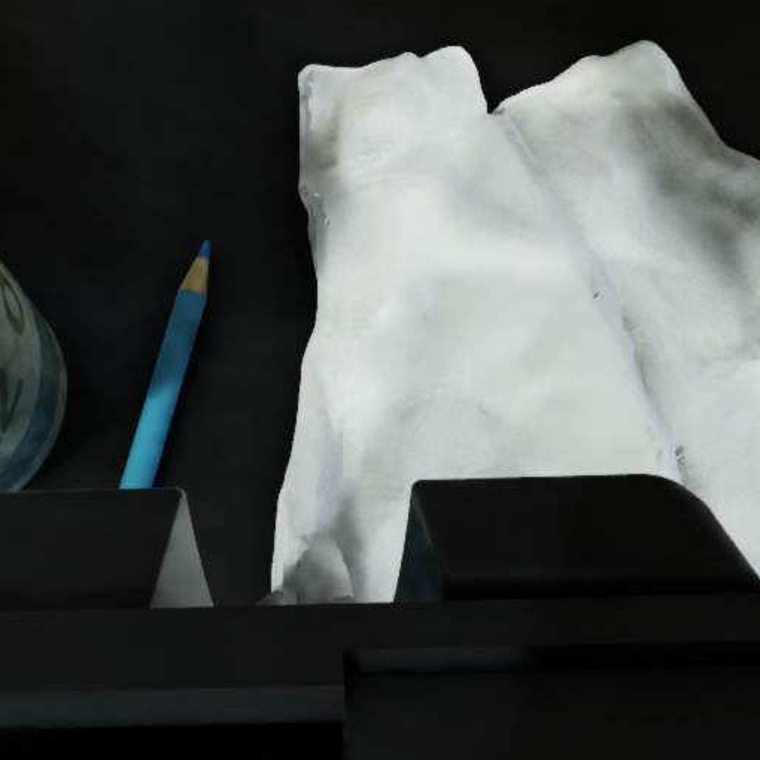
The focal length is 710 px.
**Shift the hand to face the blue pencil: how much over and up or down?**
Roughly 32 mm to the left and 41 mm up.

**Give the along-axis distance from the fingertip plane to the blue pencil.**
It's 37 mm.

